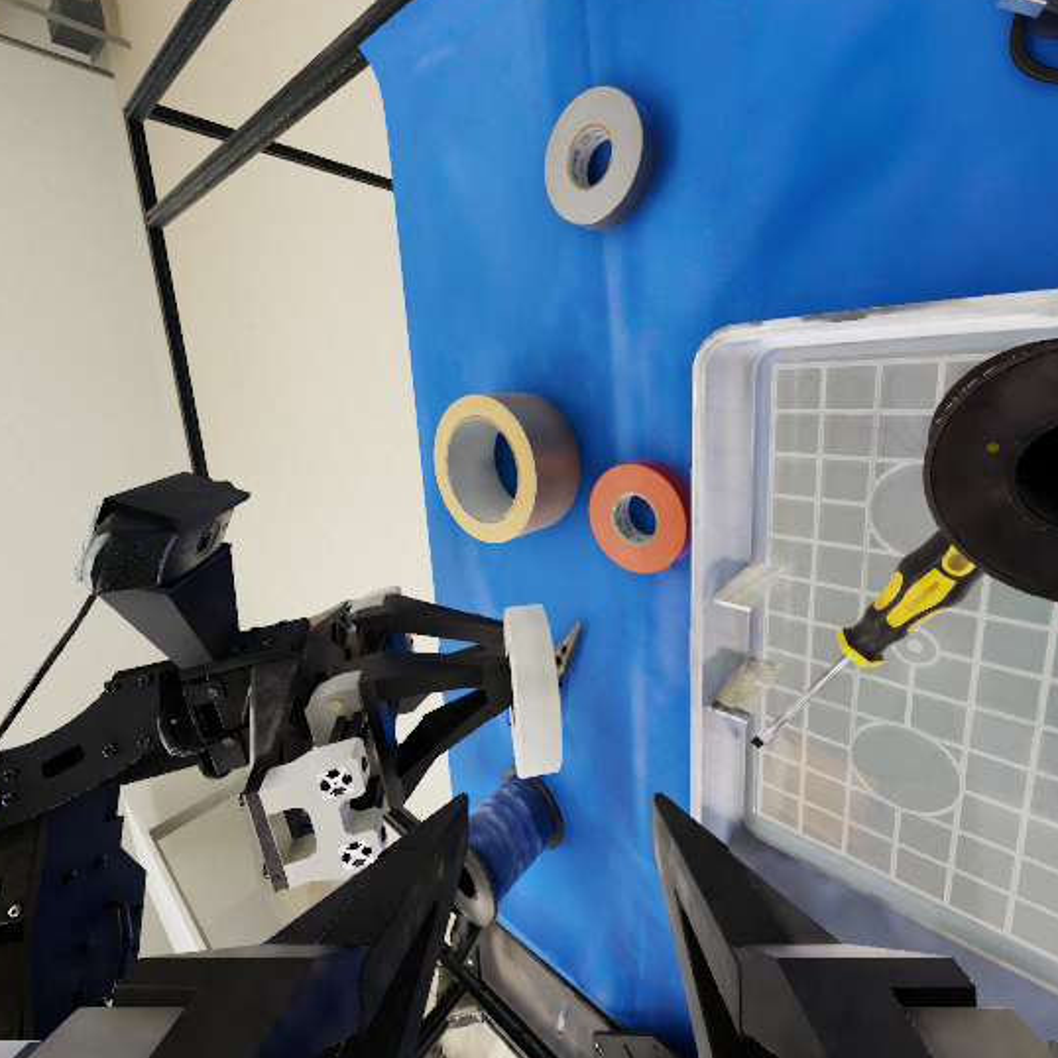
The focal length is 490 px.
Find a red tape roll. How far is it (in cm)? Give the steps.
Position in the image: (677, 524)
Edges: (641, 460), (641, 573)
Span in the image = 573 − 460 = 113 px
Physical span ≈ 7.6 cm
Distance = focal length × physical span / span in the image = 490 × 7.6 / 113 = 33.0 cm
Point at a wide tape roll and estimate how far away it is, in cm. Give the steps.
Position in the image: (520, 421)
Edges: (507, 393), (507, 540)
Span in the image = 540 − 393 = 147 px
Physical span ≈ 10.6 cm
Distance = focal length × physical span / span in the image = 490 × 10.6 / 147 = 35.3 cm
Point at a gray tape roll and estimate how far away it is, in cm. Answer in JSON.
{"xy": [622, 113], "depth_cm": 28.0}
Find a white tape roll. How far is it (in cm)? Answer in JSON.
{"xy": [537, 683], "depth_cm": 20.0}
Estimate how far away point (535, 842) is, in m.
0.435
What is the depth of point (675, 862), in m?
0.111
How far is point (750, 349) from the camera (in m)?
0.243
